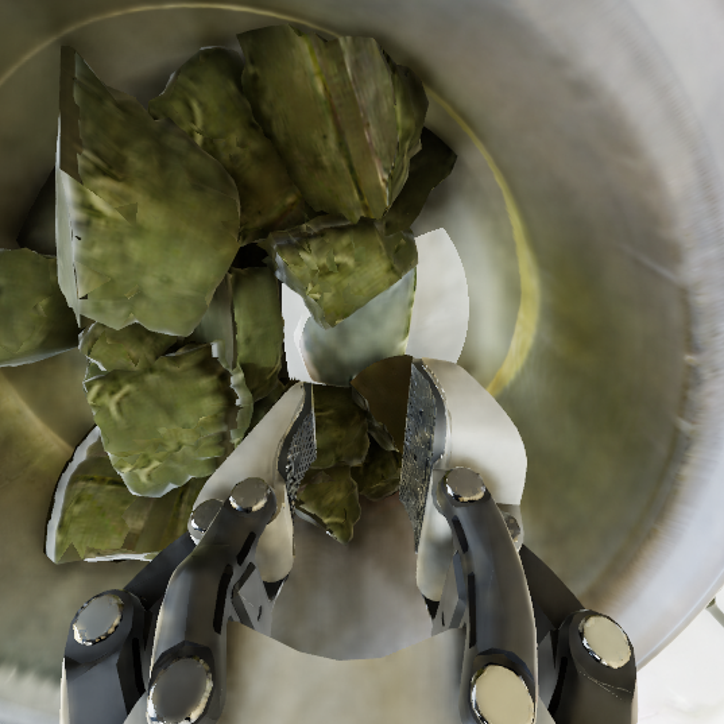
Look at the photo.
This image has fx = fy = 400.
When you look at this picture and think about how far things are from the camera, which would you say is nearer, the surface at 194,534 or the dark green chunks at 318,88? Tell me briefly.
The surface at 194,534 is closer to the camera.
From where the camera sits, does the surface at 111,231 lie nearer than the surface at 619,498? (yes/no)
Yes.
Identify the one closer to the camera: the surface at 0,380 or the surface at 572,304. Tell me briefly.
The surface at 572,304 is closer to the camera.
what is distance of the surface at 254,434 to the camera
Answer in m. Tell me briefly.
Close to 0.106 m.
